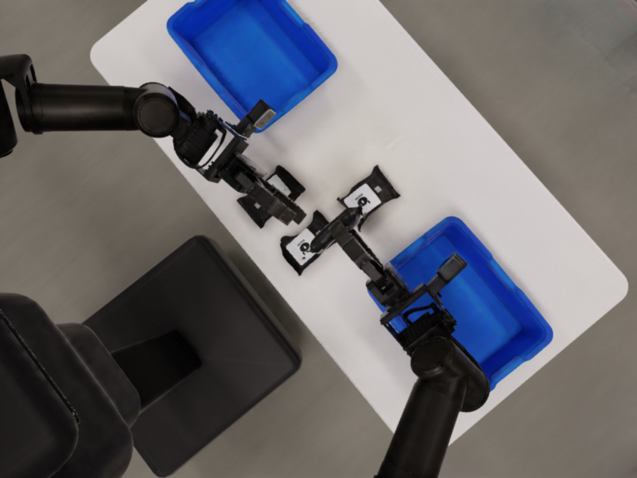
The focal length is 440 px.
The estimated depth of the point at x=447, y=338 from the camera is 0.68 m.
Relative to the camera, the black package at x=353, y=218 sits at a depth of 0.75 m.
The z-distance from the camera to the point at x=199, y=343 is 1.44 m.
